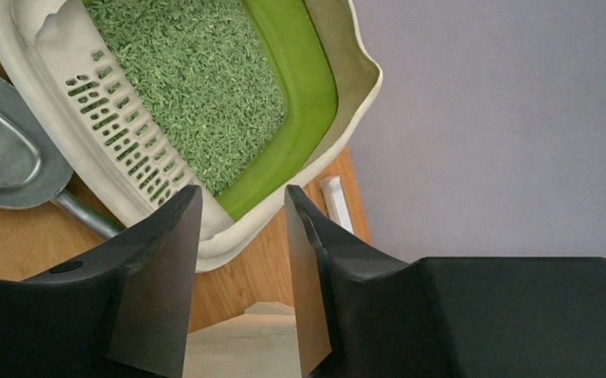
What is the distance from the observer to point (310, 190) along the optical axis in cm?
59.2

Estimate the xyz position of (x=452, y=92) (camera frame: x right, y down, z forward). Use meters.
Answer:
(0.215, -0.140, 0.568)

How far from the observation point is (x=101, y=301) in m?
0.06

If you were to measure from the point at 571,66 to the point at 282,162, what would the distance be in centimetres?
36.9

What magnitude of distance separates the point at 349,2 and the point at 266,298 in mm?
376

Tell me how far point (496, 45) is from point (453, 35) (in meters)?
0.06

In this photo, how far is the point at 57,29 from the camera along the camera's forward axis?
0.24m

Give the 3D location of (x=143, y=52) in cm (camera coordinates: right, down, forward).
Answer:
(-16.3, -13.8, 36.7)

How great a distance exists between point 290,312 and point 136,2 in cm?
35.4

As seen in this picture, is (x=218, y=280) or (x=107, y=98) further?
(x=218, y=280)

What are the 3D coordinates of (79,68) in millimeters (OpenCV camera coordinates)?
(-157, -84, 248)

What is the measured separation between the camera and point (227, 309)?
0.44m

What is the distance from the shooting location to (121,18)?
344 mm

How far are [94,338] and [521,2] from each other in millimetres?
586

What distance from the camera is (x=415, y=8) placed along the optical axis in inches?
21.98

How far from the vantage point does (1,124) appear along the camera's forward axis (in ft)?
0.91

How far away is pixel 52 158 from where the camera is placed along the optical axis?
0.29 metres

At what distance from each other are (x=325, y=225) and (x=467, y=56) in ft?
1.74

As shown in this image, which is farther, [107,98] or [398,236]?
[398,236]

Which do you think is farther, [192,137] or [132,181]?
[192,137]

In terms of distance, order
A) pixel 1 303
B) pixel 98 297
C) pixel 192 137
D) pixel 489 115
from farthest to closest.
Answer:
pixel 489 115, pixel 192 137, pixel 98 297, pixel 1 303

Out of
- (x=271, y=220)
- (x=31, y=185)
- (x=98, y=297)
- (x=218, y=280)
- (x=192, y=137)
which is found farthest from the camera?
(x=271, y=220)

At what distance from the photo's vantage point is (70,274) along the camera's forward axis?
0.209ft
